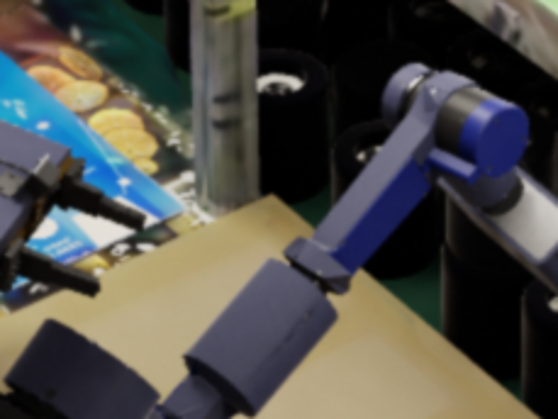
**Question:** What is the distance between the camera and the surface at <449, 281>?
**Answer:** 3.63 meters

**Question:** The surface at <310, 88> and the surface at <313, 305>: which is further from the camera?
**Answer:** the surface at <310, 88>

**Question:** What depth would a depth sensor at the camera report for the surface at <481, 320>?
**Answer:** 3.62 meters

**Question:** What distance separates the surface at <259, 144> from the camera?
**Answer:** 3.82 meters

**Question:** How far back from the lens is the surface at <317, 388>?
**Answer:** 3.61 meters

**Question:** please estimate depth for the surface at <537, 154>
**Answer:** 3.55 meters

